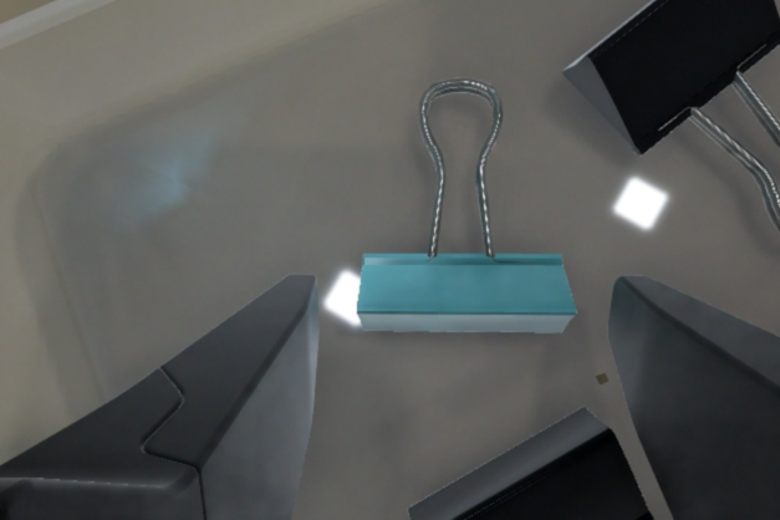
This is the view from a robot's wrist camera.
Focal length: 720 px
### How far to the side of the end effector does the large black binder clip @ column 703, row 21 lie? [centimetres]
Right 3.9 centimetres

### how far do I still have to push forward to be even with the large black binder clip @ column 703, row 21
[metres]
~0.024 metres

